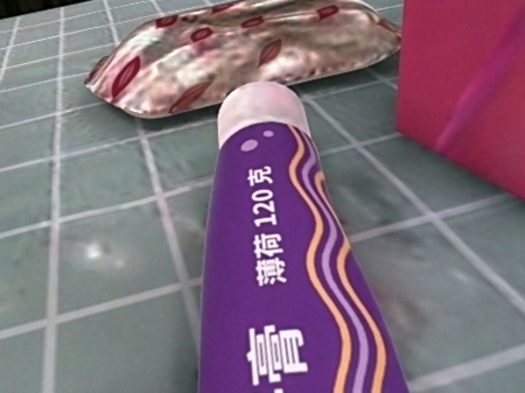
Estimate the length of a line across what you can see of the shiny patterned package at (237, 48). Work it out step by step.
Physical span ~ 14.6 cm
Edge pixels: (85, 86), (378, 14)
Span in pixels = sqrt((378 - 85)**2 + (86 - 14)**2) = 302 px
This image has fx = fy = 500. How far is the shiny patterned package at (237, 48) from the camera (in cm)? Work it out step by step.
Distance from the camera = focal length * physical span / span in pixels = 500 * 14.6 / 302 = 24.2 cm
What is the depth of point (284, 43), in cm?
23.3
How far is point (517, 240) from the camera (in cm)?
14.3
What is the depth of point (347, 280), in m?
0.112
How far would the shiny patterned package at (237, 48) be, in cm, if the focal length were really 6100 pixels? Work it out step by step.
Distance from the camera = focal length * physical span / span in pixels = 6100 * 14.6 / 302 = 294.9 cm
